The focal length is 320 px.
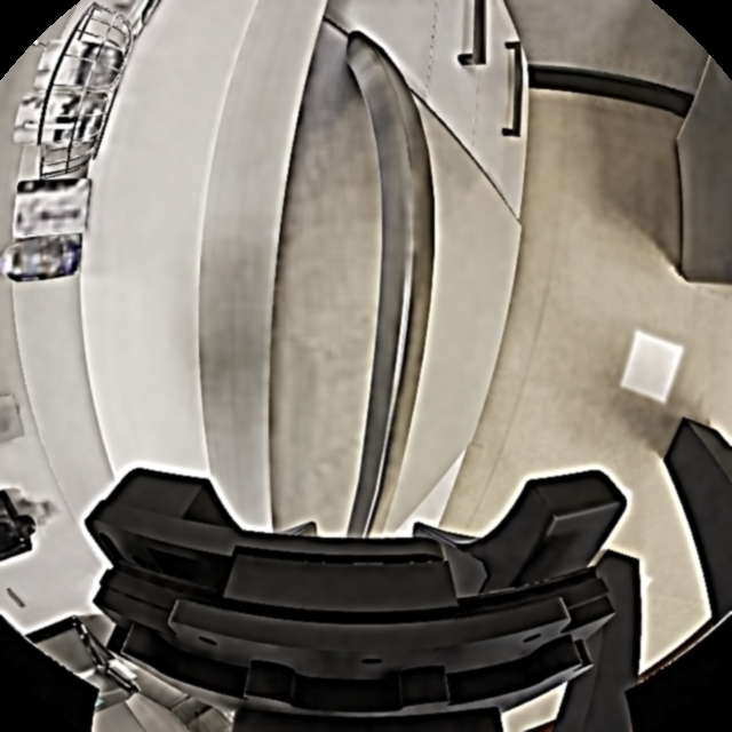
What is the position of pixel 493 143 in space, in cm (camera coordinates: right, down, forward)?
(20.9, -36.5, 40.7)

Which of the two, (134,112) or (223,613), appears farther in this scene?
(134,112)

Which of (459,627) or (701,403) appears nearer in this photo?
(459,627)

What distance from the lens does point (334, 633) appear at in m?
0.03

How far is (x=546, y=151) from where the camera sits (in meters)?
0.65

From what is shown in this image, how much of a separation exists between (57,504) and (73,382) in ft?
1.12

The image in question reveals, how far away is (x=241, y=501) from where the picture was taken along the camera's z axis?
6.32 inches

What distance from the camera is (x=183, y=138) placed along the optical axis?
4.10 inches

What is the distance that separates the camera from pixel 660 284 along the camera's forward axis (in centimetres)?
55.7

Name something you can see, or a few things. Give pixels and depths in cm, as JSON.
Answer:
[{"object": "dark wire basket", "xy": [109, 110], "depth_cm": 23.8}, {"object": "white box", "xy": [53, 200], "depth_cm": 26.4}]

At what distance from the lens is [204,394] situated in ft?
0.41

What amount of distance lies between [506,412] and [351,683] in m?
0.96

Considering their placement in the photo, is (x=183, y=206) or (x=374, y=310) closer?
(x=183, y=206)

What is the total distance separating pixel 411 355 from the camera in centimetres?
17.2

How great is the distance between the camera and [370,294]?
23.1 centimetres

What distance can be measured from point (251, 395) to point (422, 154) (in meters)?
0.16

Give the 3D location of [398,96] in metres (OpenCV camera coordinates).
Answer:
(0.018, -0.146, 0.130)

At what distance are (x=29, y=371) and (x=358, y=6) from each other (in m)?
0.77
